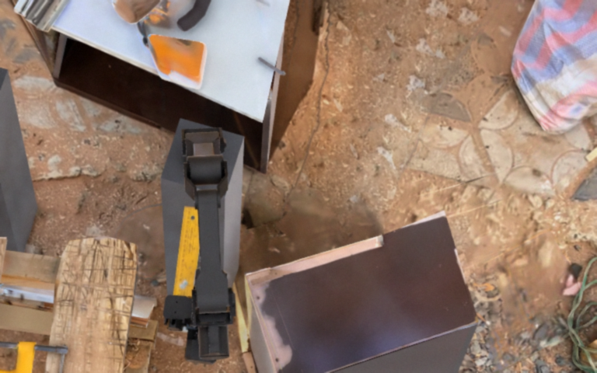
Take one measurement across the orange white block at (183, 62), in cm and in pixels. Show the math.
True span ≈ 11.8 cm
Edges: (153, 57), (204, 66)
Span in the image = √((204 - 153)² + (66 - 57)²) = 52 px
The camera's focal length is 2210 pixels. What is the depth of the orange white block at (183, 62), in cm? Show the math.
Depth = focal length · true span / span in the image = 2210 · 11.8 / 52 = 501.5 cm
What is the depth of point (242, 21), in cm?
510.2
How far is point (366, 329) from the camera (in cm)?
481.8
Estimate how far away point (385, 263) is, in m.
4.876
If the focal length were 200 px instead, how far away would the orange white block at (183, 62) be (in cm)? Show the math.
Depth = focal length · true span / span in the image = 200 · 11.8 / 52 = 45.4 cm
